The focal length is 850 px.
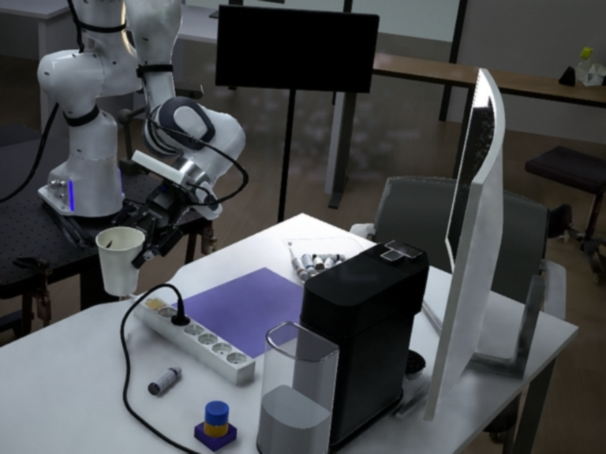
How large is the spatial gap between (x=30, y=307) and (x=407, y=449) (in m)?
0.911

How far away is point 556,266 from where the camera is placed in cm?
231.8

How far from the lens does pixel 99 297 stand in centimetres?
207.3

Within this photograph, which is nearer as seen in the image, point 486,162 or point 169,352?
point 486,162

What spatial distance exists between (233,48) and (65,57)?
3.154ft

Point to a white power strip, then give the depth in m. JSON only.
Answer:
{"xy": [155, 316], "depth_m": 1.725}

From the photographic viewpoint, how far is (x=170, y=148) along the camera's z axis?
1655 millimetres

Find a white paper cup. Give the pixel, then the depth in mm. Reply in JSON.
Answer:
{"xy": [117, 278], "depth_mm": 1559}

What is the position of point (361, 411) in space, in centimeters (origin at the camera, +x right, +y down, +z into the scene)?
(10.3, 32.3, 148.4)

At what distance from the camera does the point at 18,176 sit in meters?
2.293

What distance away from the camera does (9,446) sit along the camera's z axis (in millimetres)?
1392

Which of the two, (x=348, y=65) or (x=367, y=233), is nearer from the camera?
(x=367, y=233)

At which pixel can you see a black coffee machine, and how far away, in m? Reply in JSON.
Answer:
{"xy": [372, 318], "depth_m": 1.391}

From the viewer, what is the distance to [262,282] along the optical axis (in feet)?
6.441

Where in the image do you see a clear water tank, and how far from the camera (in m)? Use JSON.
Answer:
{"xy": [312, 383], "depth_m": 1.317}

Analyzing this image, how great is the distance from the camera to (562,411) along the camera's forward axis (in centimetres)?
286.8

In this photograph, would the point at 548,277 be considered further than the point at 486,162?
Yes

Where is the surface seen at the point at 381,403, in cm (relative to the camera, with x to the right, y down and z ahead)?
(14.2, 32.1, 153.8)

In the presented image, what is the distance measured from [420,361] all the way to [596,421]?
1441 mm

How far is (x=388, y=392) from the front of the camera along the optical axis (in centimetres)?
154.4

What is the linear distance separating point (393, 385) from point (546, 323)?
0.543 meters
